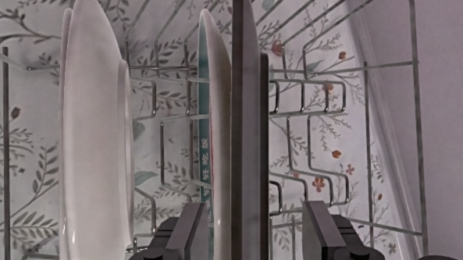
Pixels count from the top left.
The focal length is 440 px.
**How far must the fingertips go to be at the board located at <250, 107>? Answer in millimeters. Say it as you would aloud.**
Seventy-five millimetres.

**Does the surface at <108, 112> lie on the left-hand or right-hand side of the gripper?**
Left.

**If the hand keeps moving straight where it points, how far until the fingertips are level with the surface at <108, 112>? Answer in millimeters. Say it as you would aloud.**
Seventy-three millimetres.

